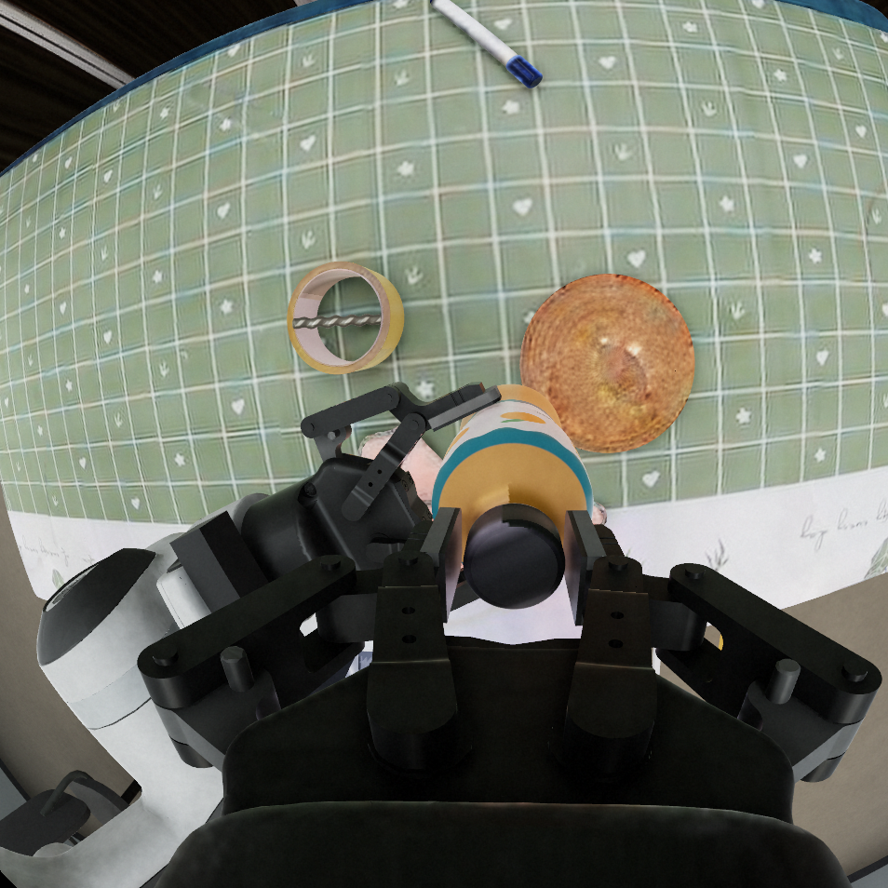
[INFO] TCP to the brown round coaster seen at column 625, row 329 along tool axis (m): 0.259
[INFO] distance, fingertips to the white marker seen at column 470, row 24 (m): 0.444
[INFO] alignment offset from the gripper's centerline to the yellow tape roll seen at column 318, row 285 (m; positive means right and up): [-0.165, 0.111]
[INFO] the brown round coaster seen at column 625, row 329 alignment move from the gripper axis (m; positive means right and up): [0.094, 0.072]
